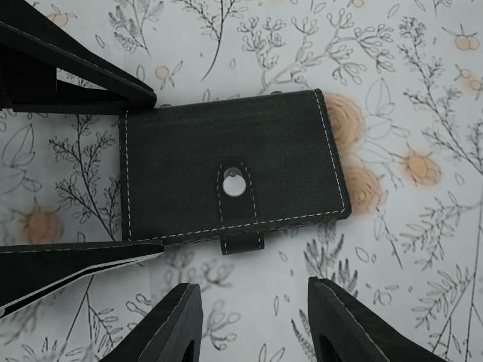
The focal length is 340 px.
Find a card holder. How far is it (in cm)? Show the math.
Location: (246, 148)
Opposite edges: (119, 188), (340, 162)
Apparent size = √((340 - 119)² + (188 - 162)²) = 223 px
Real size ≈ 10.6 cm
Depth = focal length · real size / apparent size = 340 · 10.6 / 223 = 16.2 cm
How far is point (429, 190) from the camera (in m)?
0.186
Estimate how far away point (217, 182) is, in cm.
16.0
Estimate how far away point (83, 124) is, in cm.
19.0
